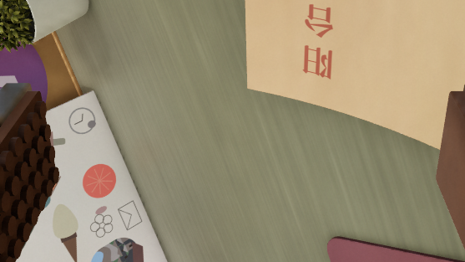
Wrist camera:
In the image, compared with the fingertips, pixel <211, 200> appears lower.
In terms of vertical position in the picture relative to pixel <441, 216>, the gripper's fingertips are further up.
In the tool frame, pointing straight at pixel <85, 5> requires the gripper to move down.
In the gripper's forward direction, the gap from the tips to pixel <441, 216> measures 16.6 cm.
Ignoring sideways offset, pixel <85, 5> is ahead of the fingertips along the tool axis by 37.4 cm.
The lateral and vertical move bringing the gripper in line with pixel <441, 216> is 10.5 cm to the right and 16.8 cm down.
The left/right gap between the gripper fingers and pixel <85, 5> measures 15.1 cm to the left.
